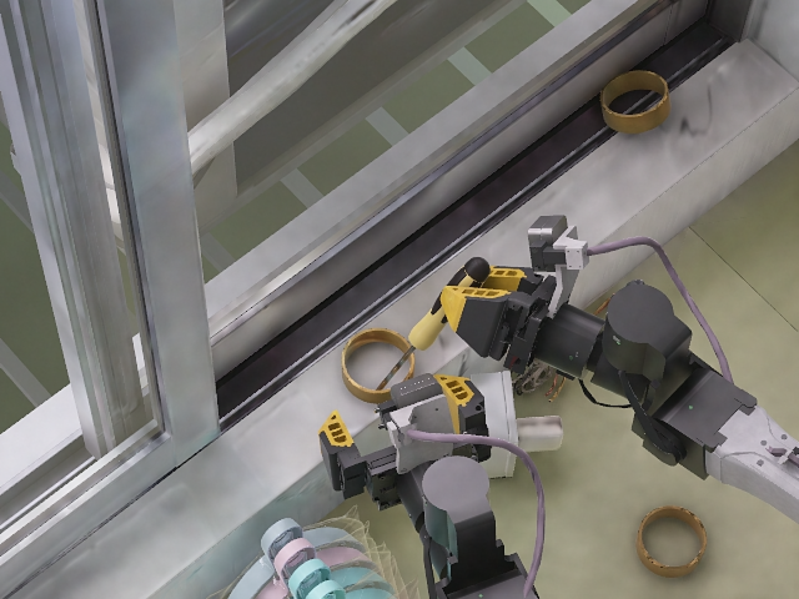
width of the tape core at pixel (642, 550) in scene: 0.07 m
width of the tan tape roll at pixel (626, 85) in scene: 0.07 m
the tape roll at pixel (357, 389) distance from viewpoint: 2.13 m
